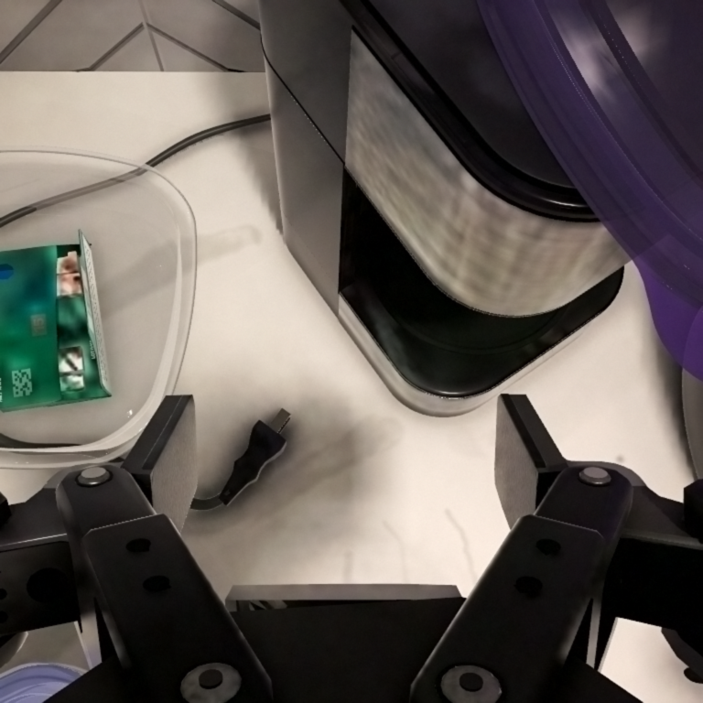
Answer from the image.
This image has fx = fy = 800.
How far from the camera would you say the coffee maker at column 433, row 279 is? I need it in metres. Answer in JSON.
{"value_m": 0.279}

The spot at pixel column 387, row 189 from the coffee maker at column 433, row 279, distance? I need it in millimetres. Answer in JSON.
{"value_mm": 36}

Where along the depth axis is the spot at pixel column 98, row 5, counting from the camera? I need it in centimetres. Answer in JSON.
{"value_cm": 44.7}

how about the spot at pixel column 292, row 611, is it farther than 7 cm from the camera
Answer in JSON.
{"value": true}

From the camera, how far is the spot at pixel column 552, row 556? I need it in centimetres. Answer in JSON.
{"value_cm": 9.9}

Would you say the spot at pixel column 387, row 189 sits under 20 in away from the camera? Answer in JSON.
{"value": true}

